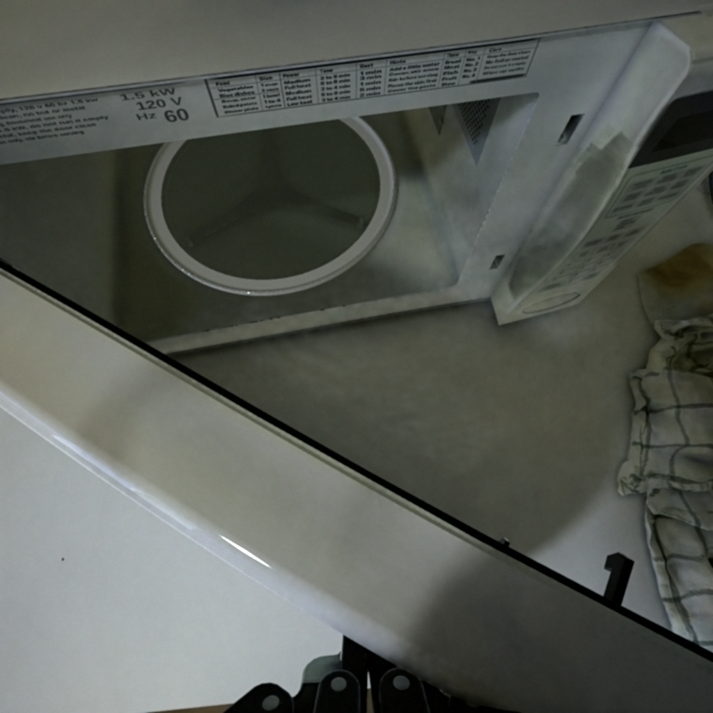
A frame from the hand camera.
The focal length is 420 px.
> the depth at the spot at (15, 550), in centimeters?
39.9 cm.
> How far does the spot at (186, 352) lie from the point of view of this shot, in centimeters?
45.5 cm.
> The spot at (584, 558) — depth, in centimeters?
40.0 cm.
> Looking at this photo, what's the depth of the spot at (215, 489), in centimeters?
12.7 cm.
